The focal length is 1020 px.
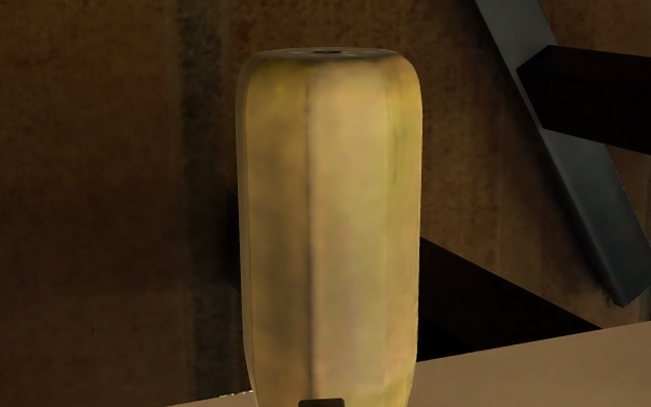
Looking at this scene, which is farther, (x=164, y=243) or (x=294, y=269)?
(x=164, y=243)

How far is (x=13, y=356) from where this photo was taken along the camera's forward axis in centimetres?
101.0

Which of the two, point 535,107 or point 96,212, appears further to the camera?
point 535,107

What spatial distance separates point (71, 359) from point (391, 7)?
493 mm

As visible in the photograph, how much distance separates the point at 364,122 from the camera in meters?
0.185

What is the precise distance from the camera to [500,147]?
3.862 feet

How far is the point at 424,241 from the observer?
0.863 meters

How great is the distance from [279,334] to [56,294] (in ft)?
2.818

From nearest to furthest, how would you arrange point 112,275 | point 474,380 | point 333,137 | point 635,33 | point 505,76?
1. point 333,137
2. point 474,380
3. point 112,275
4. point 505,76
5. point 635,33

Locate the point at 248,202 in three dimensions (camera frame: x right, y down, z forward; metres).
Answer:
(-0.015, 0.000, 0.195)

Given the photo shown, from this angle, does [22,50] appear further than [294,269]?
Yes

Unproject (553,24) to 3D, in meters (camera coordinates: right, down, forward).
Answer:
(0.261, -0.206, 1.169)

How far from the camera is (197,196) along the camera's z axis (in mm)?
1048

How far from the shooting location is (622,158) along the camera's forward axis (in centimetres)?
124.9

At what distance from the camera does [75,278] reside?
101.8 cm

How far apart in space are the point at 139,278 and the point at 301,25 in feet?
1.009

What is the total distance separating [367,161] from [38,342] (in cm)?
89.2

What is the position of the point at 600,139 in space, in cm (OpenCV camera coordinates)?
(27.8, -6.4, 103.0)

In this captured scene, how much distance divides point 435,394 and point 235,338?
24.77 inches

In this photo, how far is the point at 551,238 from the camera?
123.3cm

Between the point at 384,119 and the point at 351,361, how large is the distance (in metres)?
0.047

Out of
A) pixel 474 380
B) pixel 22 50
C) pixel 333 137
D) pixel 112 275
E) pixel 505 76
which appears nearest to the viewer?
pixel 333 137

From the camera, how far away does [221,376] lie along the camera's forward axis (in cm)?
110.3
